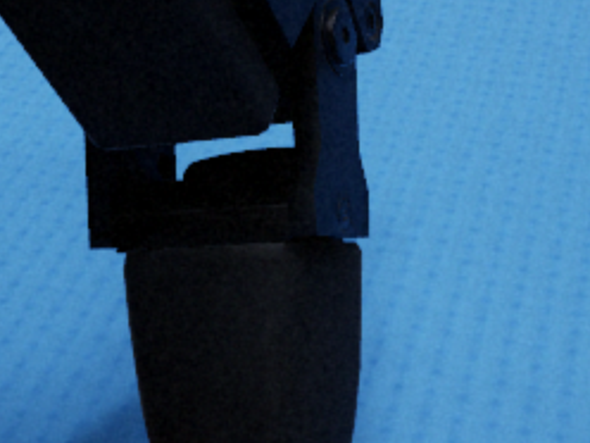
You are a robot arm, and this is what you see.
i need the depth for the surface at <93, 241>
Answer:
5.2 inches
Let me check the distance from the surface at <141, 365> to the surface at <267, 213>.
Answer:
0.8 inches
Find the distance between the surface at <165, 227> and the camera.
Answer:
5.1 inches
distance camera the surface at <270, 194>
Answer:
5.1 inches
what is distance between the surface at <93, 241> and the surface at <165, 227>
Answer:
0.3 inches
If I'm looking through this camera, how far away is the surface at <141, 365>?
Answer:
5.1 inches
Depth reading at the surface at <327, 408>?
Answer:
5.0 inches
